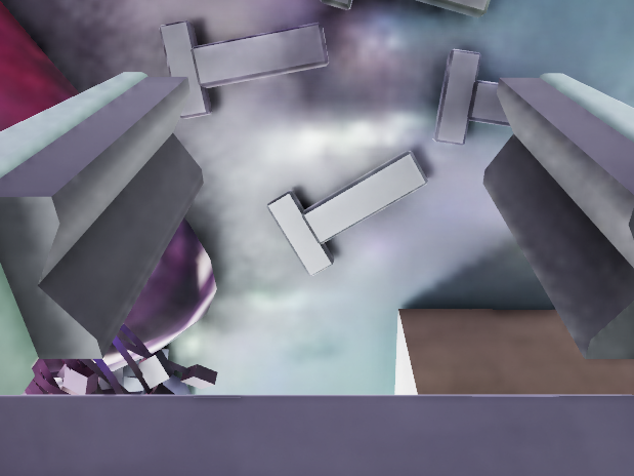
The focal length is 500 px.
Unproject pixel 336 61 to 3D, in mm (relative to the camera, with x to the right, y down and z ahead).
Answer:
(6, -50, 140)

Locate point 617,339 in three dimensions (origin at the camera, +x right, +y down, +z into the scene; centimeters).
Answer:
(3.5, 1.2, 5.6)

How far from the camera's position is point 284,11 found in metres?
0.138

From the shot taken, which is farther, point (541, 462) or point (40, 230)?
point (40, 230)

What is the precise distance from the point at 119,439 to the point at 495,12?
0.470ft

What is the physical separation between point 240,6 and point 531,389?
0.122 m

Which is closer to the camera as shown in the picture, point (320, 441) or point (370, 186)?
point (320, 441)

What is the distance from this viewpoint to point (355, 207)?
5.52 inches

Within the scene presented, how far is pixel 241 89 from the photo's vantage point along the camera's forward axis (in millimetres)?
143

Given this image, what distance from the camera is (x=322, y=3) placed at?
0.448 ft

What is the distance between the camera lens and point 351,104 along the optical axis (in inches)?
5.58

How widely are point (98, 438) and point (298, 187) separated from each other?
12.6 centimetres

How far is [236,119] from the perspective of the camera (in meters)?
0.145

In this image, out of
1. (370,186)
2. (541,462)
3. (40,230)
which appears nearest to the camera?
(541,462)

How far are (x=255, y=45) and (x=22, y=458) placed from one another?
0.125m

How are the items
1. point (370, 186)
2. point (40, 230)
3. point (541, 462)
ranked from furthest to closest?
point (370, 186) > point (40, 230) > point (541, 462)

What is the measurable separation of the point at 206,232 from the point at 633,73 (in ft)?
0.431

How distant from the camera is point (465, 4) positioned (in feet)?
0.414

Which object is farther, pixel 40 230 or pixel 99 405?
pixel 40 230

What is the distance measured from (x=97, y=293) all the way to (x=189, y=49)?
0.307 feet

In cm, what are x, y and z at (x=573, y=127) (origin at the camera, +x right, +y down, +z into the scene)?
(3.4, -1.5, 6.5)

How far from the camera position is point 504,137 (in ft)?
0.462

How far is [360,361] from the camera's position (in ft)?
0.520
